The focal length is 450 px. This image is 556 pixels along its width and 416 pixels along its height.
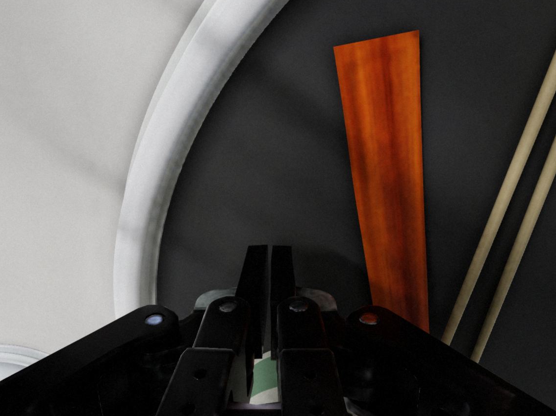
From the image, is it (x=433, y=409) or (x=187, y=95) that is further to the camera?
(x=187, y=95)

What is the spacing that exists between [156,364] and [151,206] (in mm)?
67

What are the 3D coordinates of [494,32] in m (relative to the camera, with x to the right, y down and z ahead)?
(0.070, -0.057, 0.144)

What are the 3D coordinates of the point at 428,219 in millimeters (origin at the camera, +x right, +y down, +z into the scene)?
(61, 4, 181)

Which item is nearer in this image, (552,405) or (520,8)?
(520,8)

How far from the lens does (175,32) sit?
16.2 cm

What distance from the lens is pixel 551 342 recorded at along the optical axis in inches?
8.63

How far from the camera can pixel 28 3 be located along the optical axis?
15.7 cm

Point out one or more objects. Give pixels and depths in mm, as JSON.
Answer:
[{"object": "orange strip", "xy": [372, 68], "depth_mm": 141}]

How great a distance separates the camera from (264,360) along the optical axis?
8.47 inches

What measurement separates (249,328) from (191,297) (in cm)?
8.7

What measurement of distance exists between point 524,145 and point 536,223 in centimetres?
4.2

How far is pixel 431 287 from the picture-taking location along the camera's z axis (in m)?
0.20

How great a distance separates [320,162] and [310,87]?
1.12 inches

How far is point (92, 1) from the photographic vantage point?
0.515ft

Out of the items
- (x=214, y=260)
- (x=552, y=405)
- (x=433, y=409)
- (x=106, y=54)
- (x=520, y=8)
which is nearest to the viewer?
(x=433, y=409)

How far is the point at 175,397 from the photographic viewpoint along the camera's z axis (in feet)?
0.28

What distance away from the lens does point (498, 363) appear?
22.7cm
